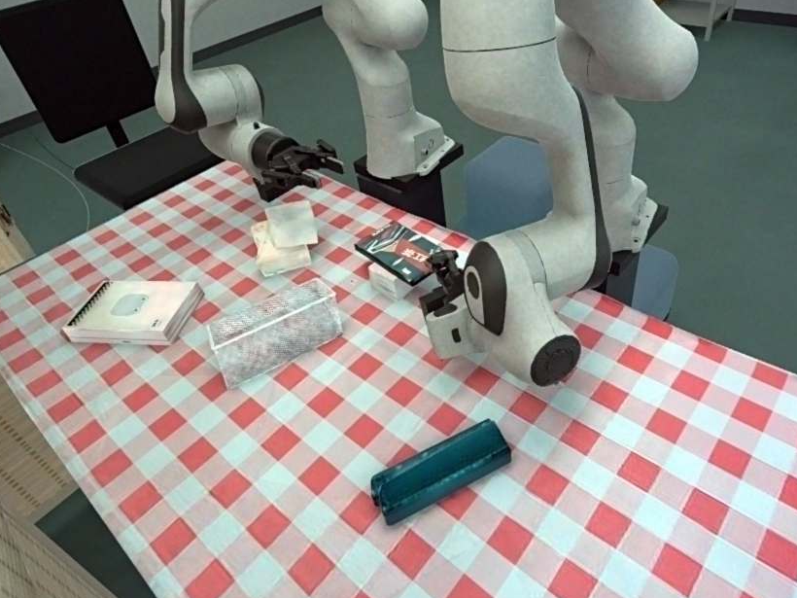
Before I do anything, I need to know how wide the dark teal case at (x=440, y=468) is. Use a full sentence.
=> The real-world width of the dark teal case at (x=440, y=468) is close to 6.1 centimetres.
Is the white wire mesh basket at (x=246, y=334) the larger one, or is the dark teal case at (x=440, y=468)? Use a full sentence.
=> The bigger of the two, the white wire mesh basket at (x=246, y=334) or the dark teal case at (x=440, y=468), is the white wire mesh basket.
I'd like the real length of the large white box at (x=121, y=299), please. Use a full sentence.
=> In real life, the large white box at (x=121, y=299) is about 19.7 centimetres long.
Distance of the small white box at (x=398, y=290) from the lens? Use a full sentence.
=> Along the camera's viewing axis, the small white box at (x=398, y=290) is 95.5 centimetres out.
